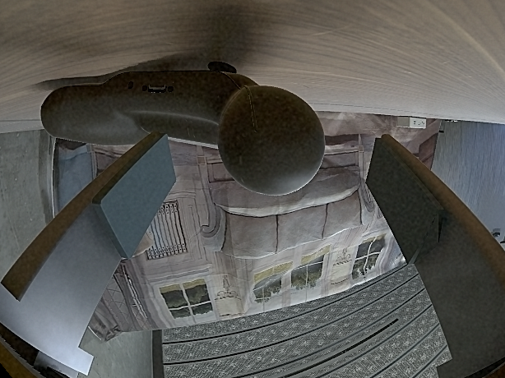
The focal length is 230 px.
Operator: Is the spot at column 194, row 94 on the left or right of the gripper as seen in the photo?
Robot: Left
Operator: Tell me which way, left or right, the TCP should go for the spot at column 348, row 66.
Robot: Right
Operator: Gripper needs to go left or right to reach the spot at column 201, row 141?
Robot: Left
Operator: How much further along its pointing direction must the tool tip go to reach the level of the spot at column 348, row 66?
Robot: Approx. 6.7 cm
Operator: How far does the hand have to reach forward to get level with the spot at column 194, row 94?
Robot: Approx. 2.1 cm
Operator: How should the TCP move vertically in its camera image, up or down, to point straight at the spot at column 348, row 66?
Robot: Up
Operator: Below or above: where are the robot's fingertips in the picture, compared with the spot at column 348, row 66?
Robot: Below
